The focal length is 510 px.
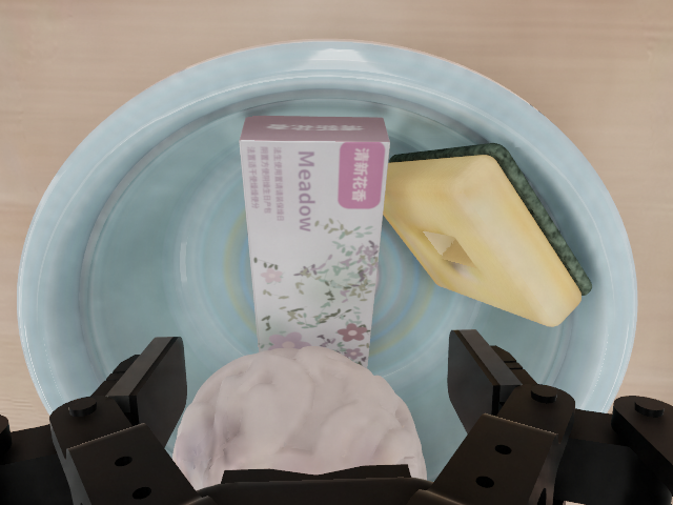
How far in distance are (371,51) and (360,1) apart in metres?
0.079

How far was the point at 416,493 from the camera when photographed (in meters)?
0.065

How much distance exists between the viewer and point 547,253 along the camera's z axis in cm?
16.9

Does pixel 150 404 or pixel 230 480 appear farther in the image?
pixel 150 404

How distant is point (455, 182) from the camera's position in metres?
0.158

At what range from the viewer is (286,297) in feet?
0.703

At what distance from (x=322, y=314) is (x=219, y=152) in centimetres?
8.4

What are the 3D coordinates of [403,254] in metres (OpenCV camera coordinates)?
(0.034, 0.001, 0.256)

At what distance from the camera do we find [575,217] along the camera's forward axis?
16.9cm

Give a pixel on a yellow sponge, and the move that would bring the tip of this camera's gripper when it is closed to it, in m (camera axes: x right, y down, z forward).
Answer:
(434, 192), offset (0.038, -0.052, 0.018)

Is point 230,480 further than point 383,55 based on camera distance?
No

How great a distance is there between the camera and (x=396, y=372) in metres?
0.286

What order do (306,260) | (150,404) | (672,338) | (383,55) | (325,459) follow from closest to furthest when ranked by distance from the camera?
(150,404) < (383,55) < (325,459) < (306,260) < (672,338)

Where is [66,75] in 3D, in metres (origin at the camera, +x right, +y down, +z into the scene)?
(-0.121, -0.080, 0.228)

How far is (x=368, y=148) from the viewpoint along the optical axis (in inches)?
6.86

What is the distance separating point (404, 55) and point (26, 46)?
0.177 meters

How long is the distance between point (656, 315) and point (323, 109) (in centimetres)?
20.8

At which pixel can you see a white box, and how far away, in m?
[308, 226], 0.193 m

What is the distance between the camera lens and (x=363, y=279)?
0.210 meters
